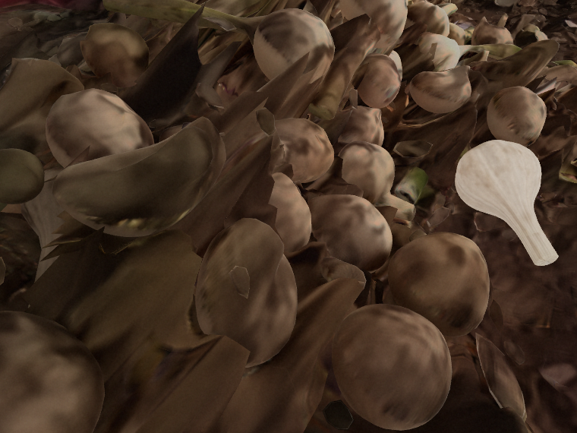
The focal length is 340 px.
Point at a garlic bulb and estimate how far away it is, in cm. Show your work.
Pixel: (381, 370)
Edge pixels: (332, 367), (451, 367)
Size in pixels = 451 - 332 = 119 px
Real size ≈ 4.0 cm
Distance = focal length * real size / size in pixels = 340 * 4.0 / 119 = 11.4 cm
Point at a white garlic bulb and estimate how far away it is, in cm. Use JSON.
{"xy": [510, 187], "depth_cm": 18.5}
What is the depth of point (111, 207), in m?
0.11
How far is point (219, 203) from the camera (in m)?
0.14
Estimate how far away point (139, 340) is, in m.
0.12
